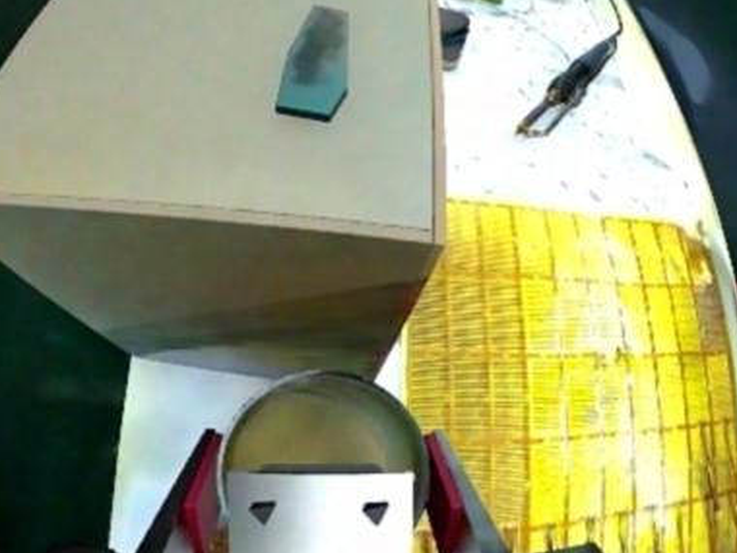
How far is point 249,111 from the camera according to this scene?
103 millimetres

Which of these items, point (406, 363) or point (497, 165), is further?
point (497, 165)

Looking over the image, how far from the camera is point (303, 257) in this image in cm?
10.4

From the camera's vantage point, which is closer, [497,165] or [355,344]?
[355,344]

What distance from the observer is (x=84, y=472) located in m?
0.218

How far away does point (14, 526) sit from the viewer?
19.7 cm

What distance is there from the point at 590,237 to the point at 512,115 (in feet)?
0.370

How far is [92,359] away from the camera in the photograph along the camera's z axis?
0.244m

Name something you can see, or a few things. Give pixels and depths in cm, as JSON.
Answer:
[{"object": "large box", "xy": [128, 109], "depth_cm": 10.1}]

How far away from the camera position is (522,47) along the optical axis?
0.381 metres

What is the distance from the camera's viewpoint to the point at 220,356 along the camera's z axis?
0.210 metres

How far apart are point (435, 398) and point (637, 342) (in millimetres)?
144

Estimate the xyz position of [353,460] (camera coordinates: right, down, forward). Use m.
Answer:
(-0.004, 0.064, 0.156)

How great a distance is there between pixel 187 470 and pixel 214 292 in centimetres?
5.5

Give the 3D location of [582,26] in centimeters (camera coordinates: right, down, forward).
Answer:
(22.7, -25.5, 41.0)

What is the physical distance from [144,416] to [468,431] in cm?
18.0

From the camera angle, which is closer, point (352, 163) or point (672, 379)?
point (352, 163)

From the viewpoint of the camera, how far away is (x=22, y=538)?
0.196 metres
